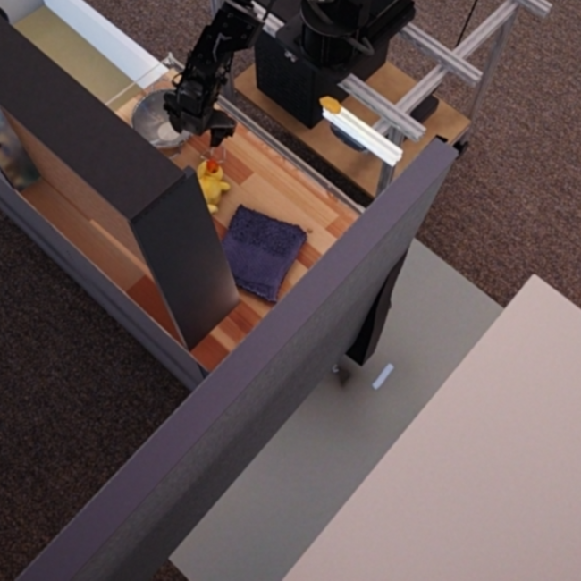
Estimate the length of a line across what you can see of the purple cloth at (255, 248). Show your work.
Actual span ≈ 9.7 cm
Edge pixels: (225, 234), (290, 266)
Span in pixels = √((290 − 225)² + (266 − 234)²) = 72 px
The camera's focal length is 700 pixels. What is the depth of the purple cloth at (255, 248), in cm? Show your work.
Distance from the camera = focal length × actual span / span in pixels = 700 × 9.7 / 72 = 94.3 cm
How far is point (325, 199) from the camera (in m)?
0.981
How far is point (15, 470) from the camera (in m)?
1.293
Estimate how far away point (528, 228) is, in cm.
158.7
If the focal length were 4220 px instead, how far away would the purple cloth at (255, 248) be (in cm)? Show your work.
Distance from the camera = focal length × actual span / span in pixels = 4220 × 9.7 / 72 = 568.5 cm
